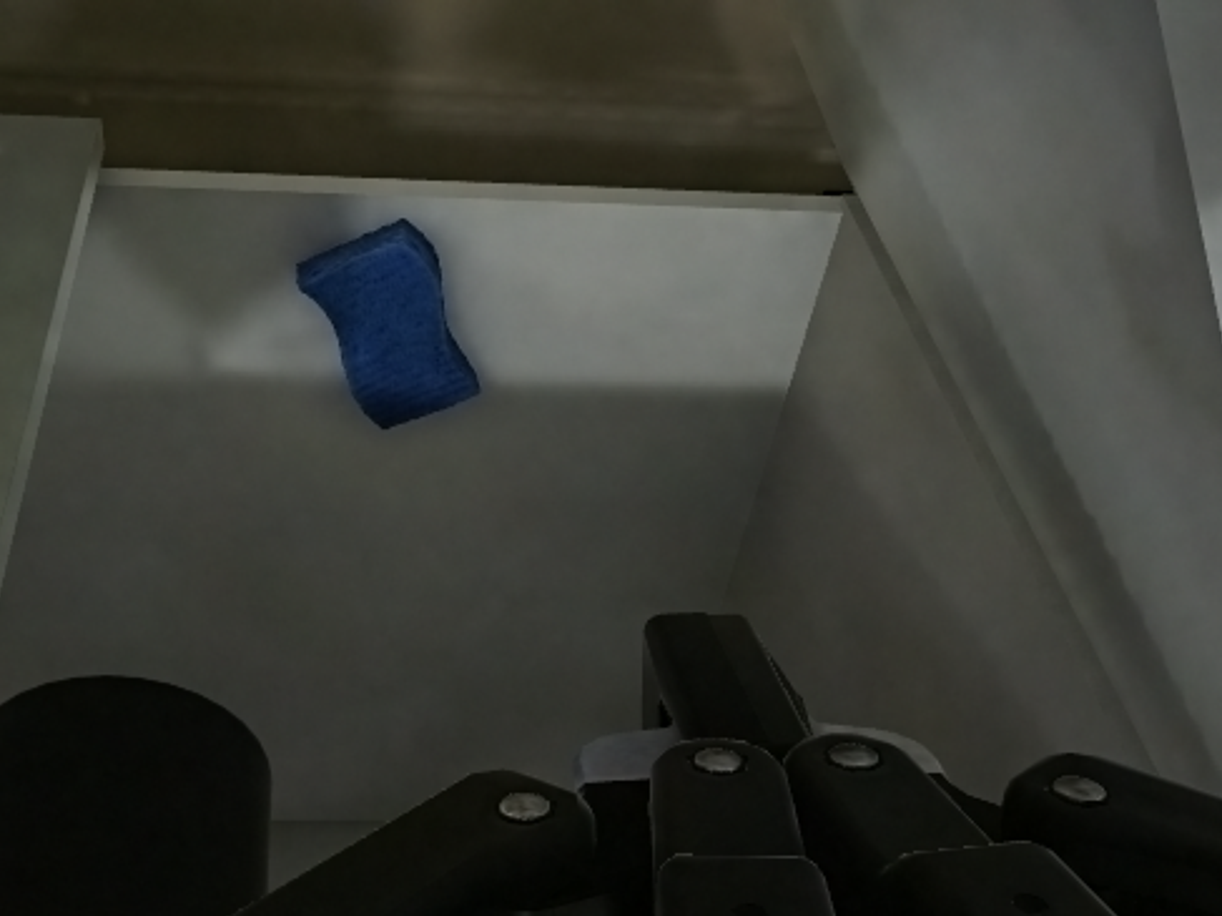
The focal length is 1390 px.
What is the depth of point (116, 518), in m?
0.913
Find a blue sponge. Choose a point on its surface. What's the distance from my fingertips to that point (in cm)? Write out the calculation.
Where the fingertips would meet: pixel (690, 687), depth ≈ 17.1 cm
Blue sponge: pixel (390, 292), depth ≈ 77.1 cm
Forward = object depth - fingertip depth = 77.1 - 17.1 = 60.0 cm
Right of the fingertips ≈ -5.6 cm
Down from the fingertips ≈ -18.2 cm
Straight-line distance = √(forward² + right² + down²) = √(60.0² + (-5.6)² + (-18.2)²) = 62.9 cm
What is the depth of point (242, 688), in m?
1.040
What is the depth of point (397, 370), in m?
0.809
